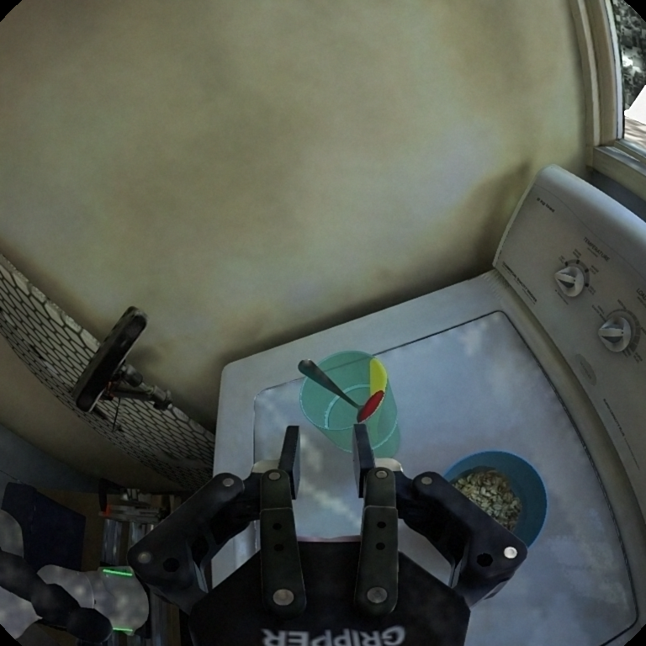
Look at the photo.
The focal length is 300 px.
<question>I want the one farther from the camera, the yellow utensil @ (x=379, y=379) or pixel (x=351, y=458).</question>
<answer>Pixel (x=351, y=458), it's more distant.</answer>
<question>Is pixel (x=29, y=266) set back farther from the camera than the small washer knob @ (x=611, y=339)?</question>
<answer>Yes</answer>
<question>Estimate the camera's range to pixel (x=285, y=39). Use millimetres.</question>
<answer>About 260 millimetres from the camera.</answer>
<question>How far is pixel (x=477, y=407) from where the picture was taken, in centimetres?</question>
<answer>I'd say 34.2 centimetres.</answer>
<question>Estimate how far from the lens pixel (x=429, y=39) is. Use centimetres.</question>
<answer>26.4 centimetres from the camera.</answer>
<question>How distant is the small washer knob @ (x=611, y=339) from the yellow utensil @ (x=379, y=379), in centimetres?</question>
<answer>27.2 centimetres or so.</answer>
